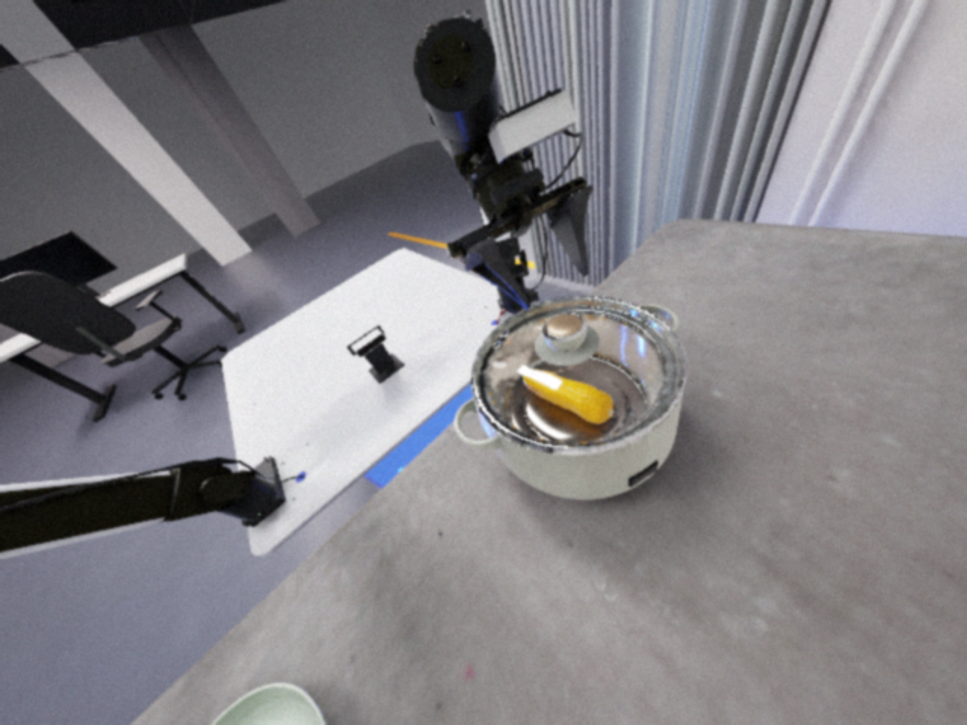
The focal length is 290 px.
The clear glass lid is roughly 22.7 cm across.
